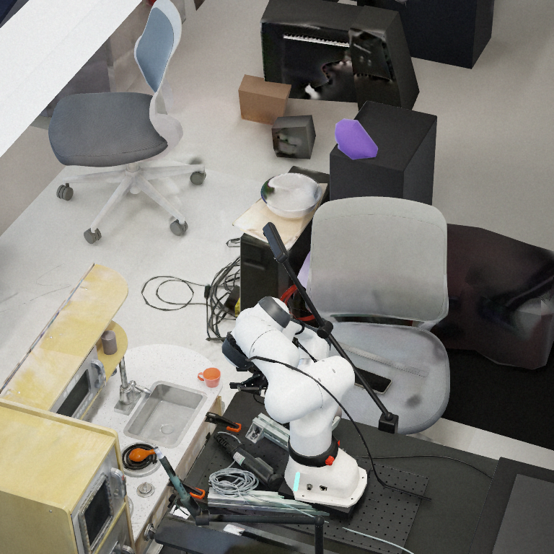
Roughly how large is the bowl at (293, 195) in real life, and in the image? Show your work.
True size ≈ 22.0 cm
Opposite edges: (261, 195), (321, 195)
Apparent size = 321 − 261 = 60 px
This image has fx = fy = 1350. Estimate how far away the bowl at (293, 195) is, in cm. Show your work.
Depth = focal length × true size ÷ apparent size = 1350 × 22.0 ÷ 60 = 495.0 cm
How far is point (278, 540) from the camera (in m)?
3.603
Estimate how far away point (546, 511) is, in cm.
353.5
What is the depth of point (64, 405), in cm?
372.7
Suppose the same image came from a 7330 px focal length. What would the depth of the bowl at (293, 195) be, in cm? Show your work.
Depth = focal length × true size ÷ apparent size = 7330 × 22.0 ÷ 60 = 2687.7 cm
